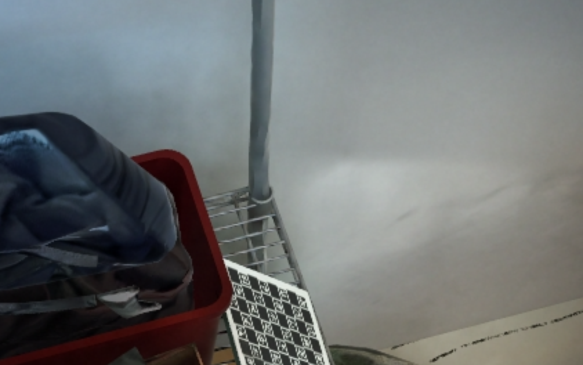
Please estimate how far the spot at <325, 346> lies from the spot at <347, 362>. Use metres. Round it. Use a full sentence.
The distance from the spot at <325, 346> to the spot at <347, 362> is 0.7 m.
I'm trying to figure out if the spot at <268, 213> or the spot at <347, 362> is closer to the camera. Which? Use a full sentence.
Comparing the spot at <268, 213> with the spot at <347, 362>, the nearer to the camera is the spot at <268, 213>.
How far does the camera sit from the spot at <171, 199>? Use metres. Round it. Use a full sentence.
The estimated depth of the spot at <171, 199> from the camera is 2.4 m.
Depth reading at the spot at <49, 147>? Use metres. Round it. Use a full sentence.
Looking through the camera, the spot at <49, 147> is about 2.1 m away.
